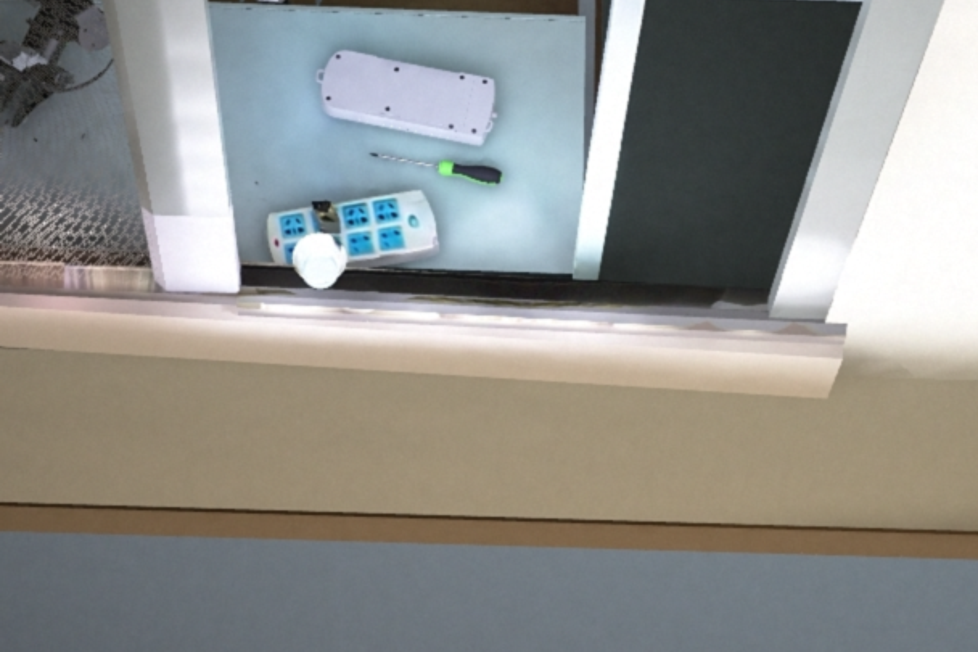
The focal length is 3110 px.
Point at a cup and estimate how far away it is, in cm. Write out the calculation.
Position in the image: (316, 259)
Edges: (302, 276), (339, 240)
Apparent size = √((339 − 302)² + (276 − 240)²) = 52 px
Real size ≈ 7.0 cm
Depth = focal length × real size ÷ apparent size = 3110 × 7.0 ÷ 52 = 418.7 cm
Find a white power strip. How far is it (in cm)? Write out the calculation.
Position in the image: (427, 113)
Edges: (399, 130), (412, 64)
Apparent size = √((412 − 399)² + (130 − 64)²) = 67 px
Real size ≈ 9.7 cm
Depth = focal length × real size ÷ apparent size = 3110 × 9.7 ÷ 67 = 450.3 cm
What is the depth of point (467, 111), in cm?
440.9
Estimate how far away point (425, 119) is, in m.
4.400
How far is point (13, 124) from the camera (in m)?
4.367
